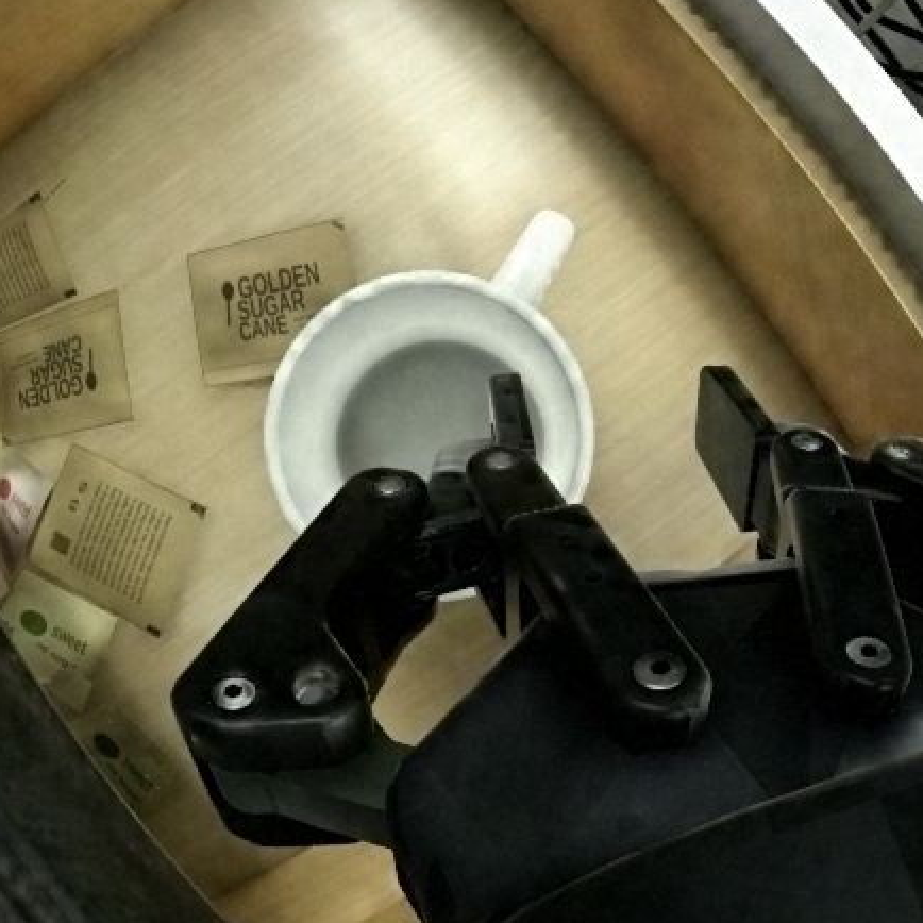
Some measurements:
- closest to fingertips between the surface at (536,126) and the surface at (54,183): surface at (536,126)
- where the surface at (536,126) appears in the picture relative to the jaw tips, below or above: above
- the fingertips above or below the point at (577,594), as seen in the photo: above
